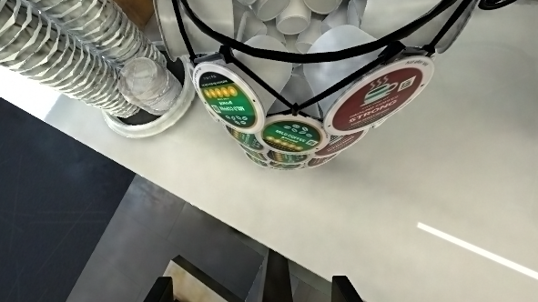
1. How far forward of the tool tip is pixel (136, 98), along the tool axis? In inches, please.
8.6
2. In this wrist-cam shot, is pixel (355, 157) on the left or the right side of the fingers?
right
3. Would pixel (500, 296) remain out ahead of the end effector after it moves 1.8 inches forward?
Yes
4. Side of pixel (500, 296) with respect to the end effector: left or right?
right
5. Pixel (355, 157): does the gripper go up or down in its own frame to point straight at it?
up
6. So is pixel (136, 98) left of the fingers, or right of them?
left
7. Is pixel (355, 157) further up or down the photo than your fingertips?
Up
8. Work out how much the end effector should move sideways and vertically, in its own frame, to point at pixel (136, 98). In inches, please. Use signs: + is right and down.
(-8.0, -5.4)
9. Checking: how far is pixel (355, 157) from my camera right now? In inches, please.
12.0
